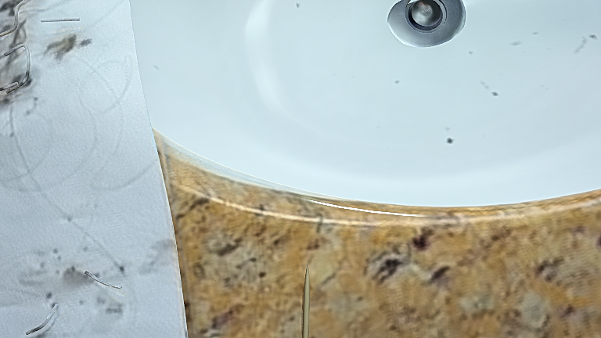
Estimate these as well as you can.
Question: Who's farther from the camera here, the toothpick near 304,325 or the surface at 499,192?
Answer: surface at 499,192

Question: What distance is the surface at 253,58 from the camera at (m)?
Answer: 0.313

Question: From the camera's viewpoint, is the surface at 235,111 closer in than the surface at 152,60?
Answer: nope

